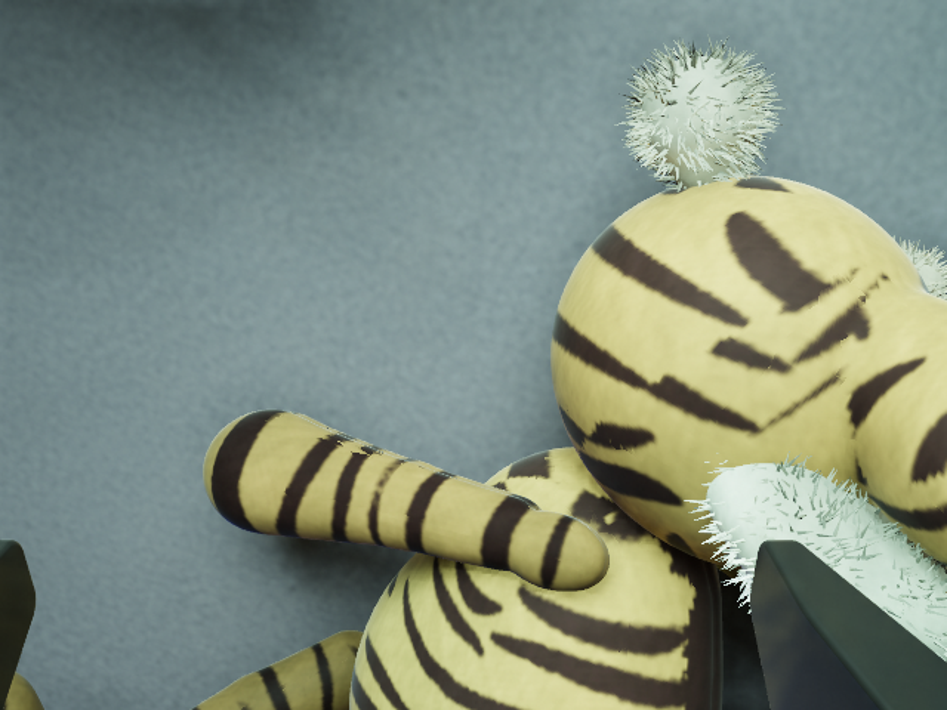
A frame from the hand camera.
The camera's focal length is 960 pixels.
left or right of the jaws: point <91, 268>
Left.
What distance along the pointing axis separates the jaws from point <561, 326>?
It's 8.4 centimetres.
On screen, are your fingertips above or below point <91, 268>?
The fingertips appear below point <91, 268> in the camera image.
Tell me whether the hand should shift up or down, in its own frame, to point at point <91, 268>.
You'd move down.
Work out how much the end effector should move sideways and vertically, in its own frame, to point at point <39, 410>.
Go 11.0 centimetres to the left and 6.3 centimetres down.
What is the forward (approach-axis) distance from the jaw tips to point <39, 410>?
13.6 centimetres more.
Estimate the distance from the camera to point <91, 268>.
Depth: 24.9 centimetres.
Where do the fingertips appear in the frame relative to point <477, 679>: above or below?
In the frame, the fingertips are above point <477, 679>.
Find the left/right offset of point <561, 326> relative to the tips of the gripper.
That's 2.7 centimetres to the right.
